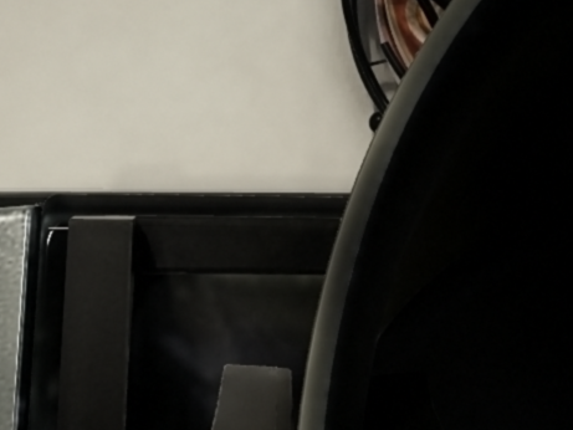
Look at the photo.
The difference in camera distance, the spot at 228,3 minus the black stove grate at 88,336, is 2.3 inches.
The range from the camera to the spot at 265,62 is 11.8 inches.
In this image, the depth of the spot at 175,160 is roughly 11.4 inches.
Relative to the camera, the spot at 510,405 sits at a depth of 7.8 inches.
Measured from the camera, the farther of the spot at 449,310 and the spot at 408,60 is the spot at 408,60.
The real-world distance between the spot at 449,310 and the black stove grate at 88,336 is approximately 3.4 inches.
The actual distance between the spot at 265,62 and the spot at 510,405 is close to 5.3 inches.
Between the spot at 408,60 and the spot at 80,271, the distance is 3.6 inches.
